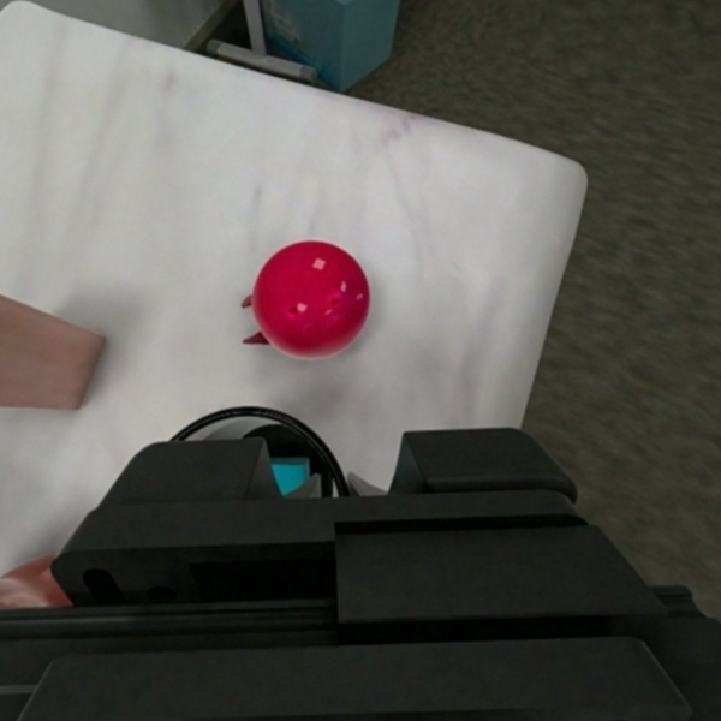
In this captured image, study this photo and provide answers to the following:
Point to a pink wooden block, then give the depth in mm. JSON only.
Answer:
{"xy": [5, 343], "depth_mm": 143}

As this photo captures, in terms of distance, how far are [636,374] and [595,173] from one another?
2.602 ft

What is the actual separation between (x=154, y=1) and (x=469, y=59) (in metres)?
1.330

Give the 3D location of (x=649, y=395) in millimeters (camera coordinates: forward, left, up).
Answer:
(1084, -858, -89)

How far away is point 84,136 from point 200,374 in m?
0.283

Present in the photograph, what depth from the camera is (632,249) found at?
119.6 centimetres

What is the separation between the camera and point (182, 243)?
0.239 m

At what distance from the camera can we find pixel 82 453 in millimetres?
199

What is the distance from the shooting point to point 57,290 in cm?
21.6

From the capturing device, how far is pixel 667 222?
1239mm

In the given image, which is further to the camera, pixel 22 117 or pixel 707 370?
pixel 707 370

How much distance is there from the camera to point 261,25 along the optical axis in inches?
40.76

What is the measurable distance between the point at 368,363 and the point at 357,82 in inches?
62.27

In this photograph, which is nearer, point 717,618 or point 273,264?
point 273,264

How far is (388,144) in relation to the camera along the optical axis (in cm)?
28.7

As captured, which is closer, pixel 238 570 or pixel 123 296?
pixel 238 570

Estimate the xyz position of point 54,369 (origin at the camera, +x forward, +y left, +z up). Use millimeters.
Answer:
(176, 208, -5)

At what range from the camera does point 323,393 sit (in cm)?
23.1
